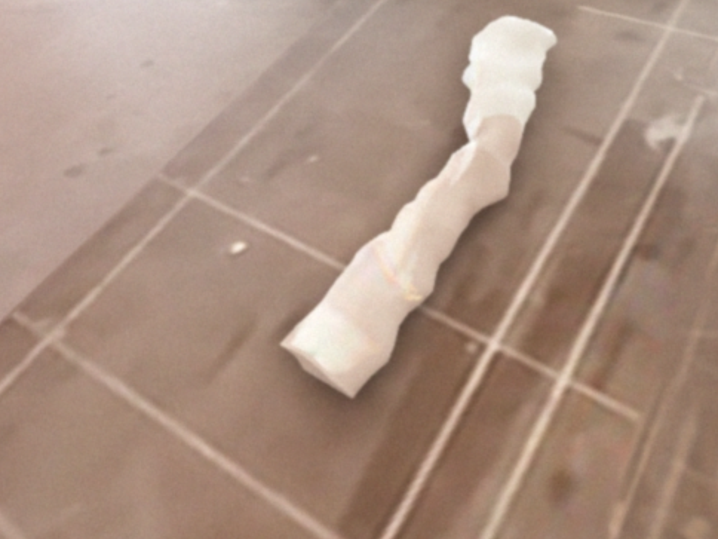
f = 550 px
Comparing the crumpled white paper roll at (344, 342) and the surface at (536, 82), the smaller distance from the camera belongs to the crumpled white paper roll at (344, 342).
Comparing the surface at (361, 322) and the surface at (478, 162), the smaller distance from the camera belongs to the surface at (361, 322).
In camera coordinates, the surface at (479, 189) has a depth of 318 millimeters.
Taking depth into account, the surface at (536, 82) and the crumpled white paper roll at (344, 342) are 222 millimeters apart.
